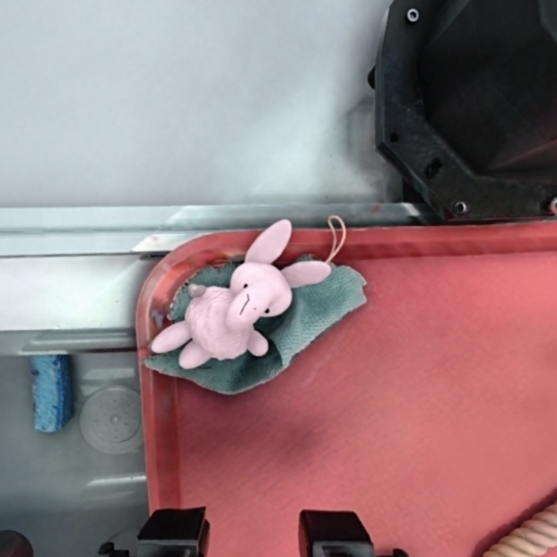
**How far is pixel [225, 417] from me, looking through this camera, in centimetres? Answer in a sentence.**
It's 19.4 centimetres away.

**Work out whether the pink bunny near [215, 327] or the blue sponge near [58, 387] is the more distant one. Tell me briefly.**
The blue sponge, I'd say.

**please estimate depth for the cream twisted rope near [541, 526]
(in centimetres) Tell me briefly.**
Maybe 22.1 centimetres.

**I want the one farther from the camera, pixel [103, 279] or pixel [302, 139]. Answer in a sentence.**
Pixel [302, 139] lies farther out.

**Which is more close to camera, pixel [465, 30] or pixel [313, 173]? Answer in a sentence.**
The nearer one is pixel [465, 30].

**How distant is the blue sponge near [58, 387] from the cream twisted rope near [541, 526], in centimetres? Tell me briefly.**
Just about 37.8 centimetres.

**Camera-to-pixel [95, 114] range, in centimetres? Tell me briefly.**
Estimated at 20.0 centimetres.

